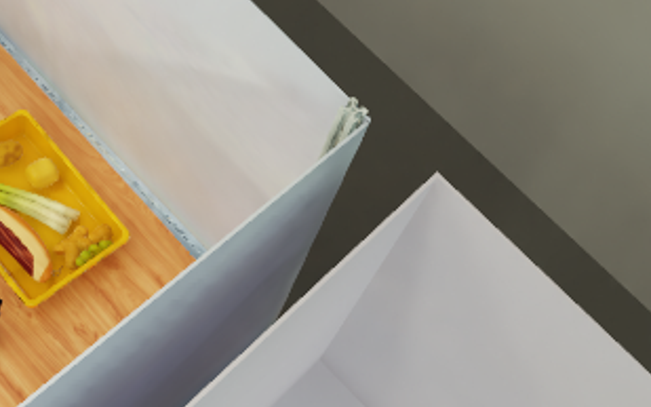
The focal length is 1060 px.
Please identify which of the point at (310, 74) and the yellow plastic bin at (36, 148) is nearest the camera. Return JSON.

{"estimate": "point at (310, 74)"}

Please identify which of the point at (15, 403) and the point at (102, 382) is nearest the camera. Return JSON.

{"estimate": "point at (102, 382)"}

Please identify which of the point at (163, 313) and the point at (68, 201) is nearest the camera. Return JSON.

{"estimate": "point at (163, 313)"}

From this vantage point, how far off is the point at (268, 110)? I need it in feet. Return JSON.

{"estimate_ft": 5.6}

